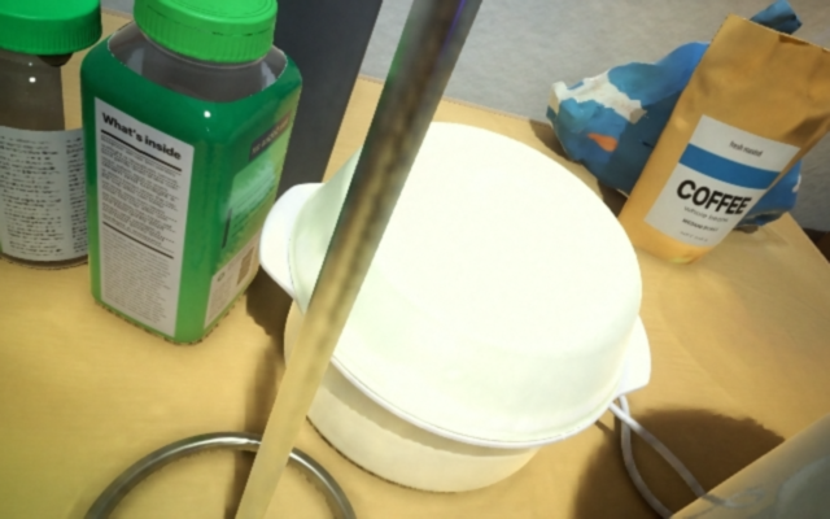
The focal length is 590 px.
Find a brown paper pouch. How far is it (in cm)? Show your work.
Location: (730, 151)
Edge pixels: (671, 263), (796, 37)
Span in the image = √((796 - 671)² + (263 - 37)²) = 258 px
Actual span ≈ 22.1 cm
Distance = focal length × actual span / span in the image = 590 × 22.1 / 258 = 50.5 cm
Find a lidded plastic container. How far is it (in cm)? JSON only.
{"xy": [367, 431], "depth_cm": 31.1}
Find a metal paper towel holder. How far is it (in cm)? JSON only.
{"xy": [374, 199], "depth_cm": 10.4}
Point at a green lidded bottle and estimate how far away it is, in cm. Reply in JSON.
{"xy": [178, 275], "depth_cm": 30.8}
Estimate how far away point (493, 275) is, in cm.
26.9
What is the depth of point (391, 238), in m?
0.269
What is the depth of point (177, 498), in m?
0.295
